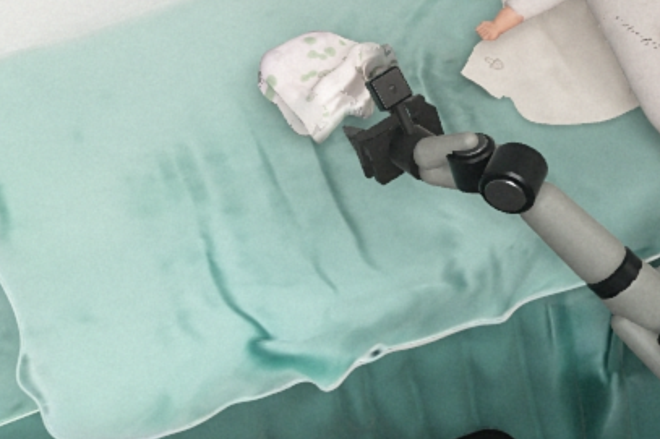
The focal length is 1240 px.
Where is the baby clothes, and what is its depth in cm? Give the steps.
Location: (323, 98)
Edges: (277, 105), (390, 45)
Apparent span = √((390 − 277)² + (105 − 45)²) = 128 px
Physical span ≈ 18.2 cm
Depth = focal length × physical span ÷ apparent span = 1240 × 18.2 ÷ 128 = 176.3 cm
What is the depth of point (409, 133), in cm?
149.1
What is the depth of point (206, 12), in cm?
187.0
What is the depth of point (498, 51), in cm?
173.1
